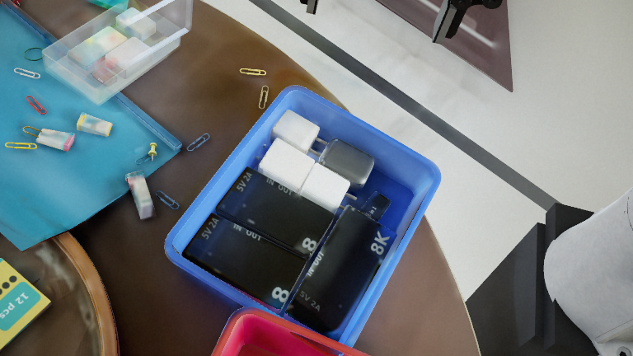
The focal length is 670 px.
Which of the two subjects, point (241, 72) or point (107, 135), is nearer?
point (107, 135)

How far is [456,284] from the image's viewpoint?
725 millimetres

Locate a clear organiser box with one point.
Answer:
(152,30)

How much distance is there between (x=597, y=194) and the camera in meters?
1.722

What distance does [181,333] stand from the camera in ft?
2.143

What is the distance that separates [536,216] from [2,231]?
132.9cm

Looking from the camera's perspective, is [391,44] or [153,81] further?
[391,44]

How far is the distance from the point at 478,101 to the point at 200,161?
4.045 ft

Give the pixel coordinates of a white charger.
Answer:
[330, 189]

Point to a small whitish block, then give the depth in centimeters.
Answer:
(86, 122), 74.5 centimeters

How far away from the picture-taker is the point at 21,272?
0.642 m

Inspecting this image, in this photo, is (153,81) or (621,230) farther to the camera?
(153,81)

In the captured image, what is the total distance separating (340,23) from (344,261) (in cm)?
133.3

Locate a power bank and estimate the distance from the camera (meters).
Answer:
(339,282), 0.684 meters

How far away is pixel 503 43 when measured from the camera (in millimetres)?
1958

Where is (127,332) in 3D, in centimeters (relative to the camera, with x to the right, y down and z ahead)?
(-18.1, 14.8, 64.6)

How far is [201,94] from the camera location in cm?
80.8

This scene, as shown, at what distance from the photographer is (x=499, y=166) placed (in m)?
1.726

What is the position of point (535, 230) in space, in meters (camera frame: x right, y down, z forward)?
(0.255, 0.061, 0.785)

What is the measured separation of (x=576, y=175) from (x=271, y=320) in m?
1.339

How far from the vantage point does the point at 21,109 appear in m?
0.745

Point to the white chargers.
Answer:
[288,171]
